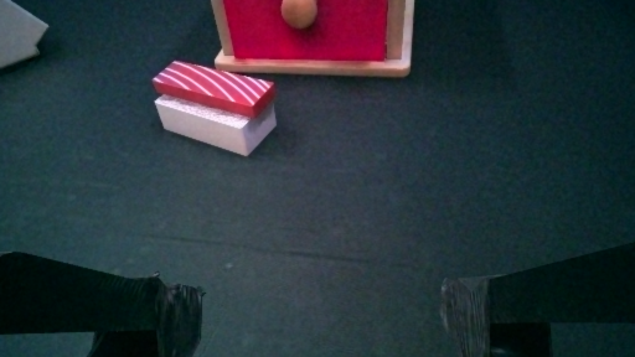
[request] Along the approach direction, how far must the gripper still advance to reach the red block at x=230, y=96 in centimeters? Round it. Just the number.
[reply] 14
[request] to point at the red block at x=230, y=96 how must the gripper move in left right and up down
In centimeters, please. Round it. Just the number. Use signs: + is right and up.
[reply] (-5, 7)
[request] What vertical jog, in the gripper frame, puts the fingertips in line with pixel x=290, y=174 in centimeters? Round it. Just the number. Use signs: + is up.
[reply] 3
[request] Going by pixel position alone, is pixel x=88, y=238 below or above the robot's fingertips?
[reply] Above
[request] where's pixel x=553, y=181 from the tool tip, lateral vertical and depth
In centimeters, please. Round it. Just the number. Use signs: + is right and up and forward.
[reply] (13, 3, 12)
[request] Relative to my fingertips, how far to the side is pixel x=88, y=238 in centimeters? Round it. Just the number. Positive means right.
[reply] -12
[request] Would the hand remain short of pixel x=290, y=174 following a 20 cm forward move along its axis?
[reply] Nope
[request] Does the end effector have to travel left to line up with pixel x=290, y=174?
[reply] Yep
